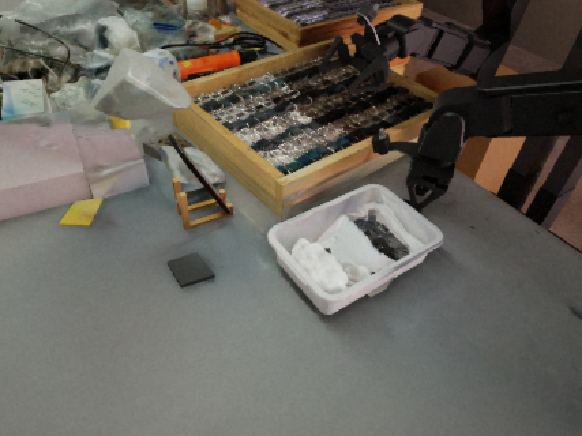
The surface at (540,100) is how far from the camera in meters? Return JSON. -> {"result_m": 0.613}
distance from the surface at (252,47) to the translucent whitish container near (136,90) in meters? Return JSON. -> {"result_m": 0.571}
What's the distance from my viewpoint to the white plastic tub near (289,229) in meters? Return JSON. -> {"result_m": 0.710}
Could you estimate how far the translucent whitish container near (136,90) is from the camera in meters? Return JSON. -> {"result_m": 0.822}
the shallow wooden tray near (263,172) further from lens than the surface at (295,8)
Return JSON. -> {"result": false}
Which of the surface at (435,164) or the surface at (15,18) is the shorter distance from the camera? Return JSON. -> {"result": "surface at (435,164)"}
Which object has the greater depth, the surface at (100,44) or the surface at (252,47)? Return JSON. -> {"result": "surface at (252,47)"}
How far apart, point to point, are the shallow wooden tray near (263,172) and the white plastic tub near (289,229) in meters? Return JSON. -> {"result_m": 0.122}
